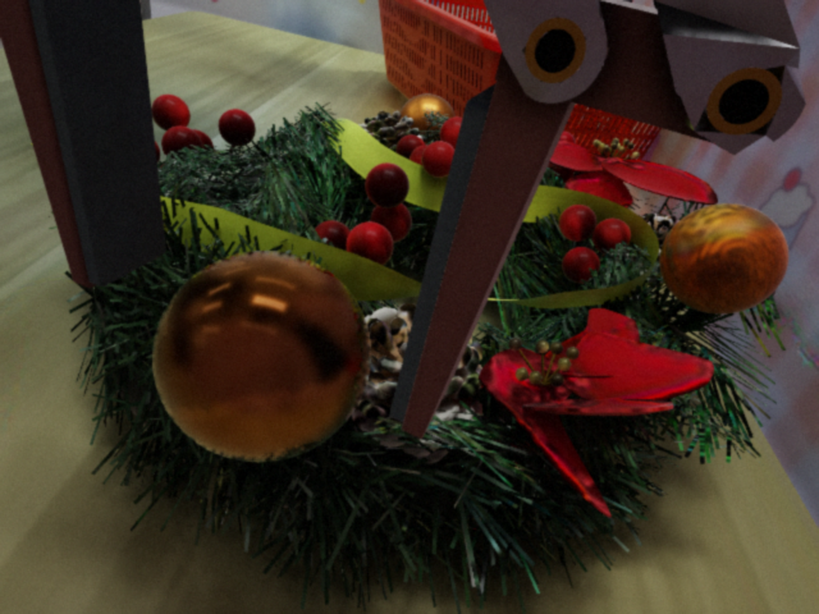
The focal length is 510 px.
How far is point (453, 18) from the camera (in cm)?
41.2
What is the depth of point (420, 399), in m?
0.090
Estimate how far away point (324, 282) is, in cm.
11.0
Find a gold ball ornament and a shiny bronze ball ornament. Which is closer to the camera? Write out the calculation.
Gold ball ornament: at (726, 264), depth ≈ 16.2 cm
Shiny bronze ball ornament: at (265, 324), depth ≈ 9.8 cm
Compare the depths: 9.8 < 16.2
Closer: shiny bronze ball ornament
